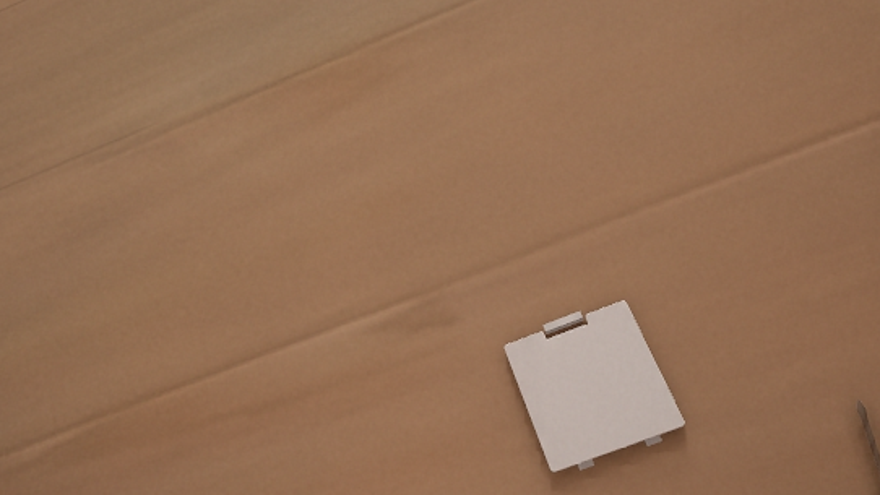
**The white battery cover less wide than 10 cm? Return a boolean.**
true

